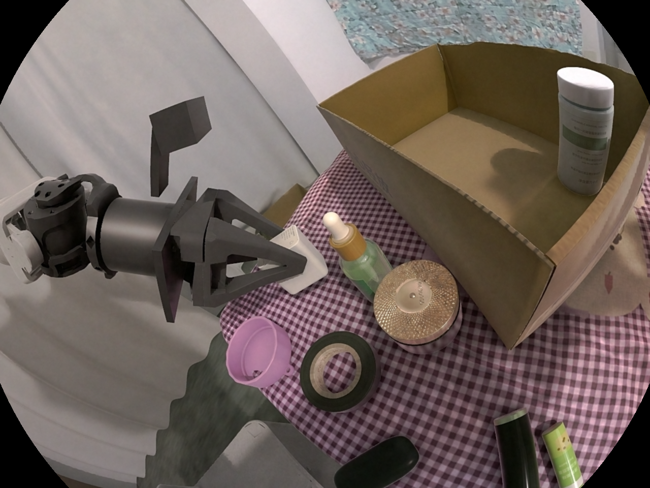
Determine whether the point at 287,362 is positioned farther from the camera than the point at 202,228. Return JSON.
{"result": true}
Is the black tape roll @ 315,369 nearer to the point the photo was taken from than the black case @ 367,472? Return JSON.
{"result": false}
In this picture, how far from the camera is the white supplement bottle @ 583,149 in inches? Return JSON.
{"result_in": 4}
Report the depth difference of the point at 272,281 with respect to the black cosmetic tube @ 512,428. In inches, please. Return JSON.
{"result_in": 4}
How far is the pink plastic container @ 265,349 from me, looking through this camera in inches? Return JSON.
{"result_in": 9}
